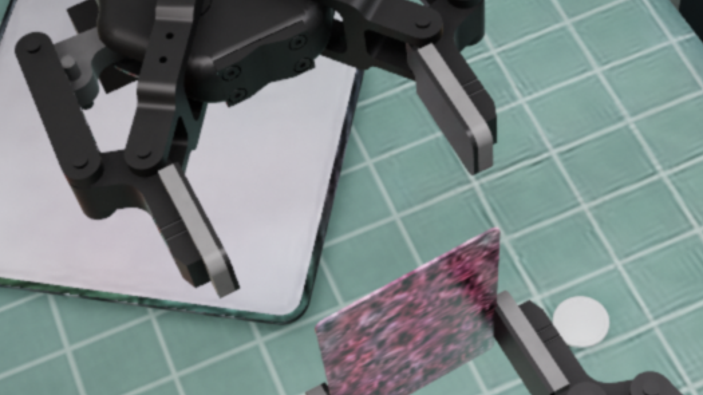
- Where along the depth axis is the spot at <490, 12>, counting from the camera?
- 84.8 cm from the camera.
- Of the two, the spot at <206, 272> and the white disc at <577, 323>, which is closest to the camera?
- It looks like the spot at <206, 272> is nearer.
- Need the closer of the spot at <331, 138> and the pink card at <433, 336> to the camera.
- The pink card at <433, 336> is closer to the camera.
